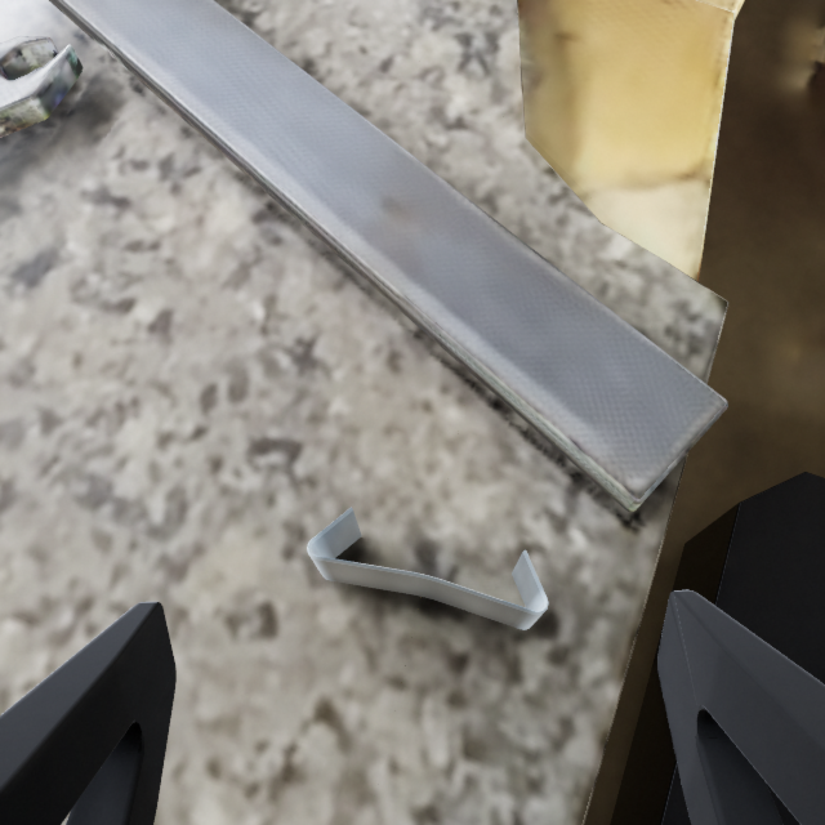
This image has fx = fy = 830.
From the tips of the fingers, how far is it to the flat steel bar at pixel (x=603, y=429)?
3in.
Moving forward 4in along where it's aimed, does the hand stay short of the bent metal strip?
No.
To center the spot at pixel (x=227, y=75) on the gripper's axis, what sideways and vertical motion is required?
Left: 2in and up: 2in.
How far the fingers are from the spot at pixel (x=375, y=271)?
4in.
Tell me whether the jaws would still fall short of the spot at pixel (x=593, y=440) once pushed 1.7in along their axis.
Yes.
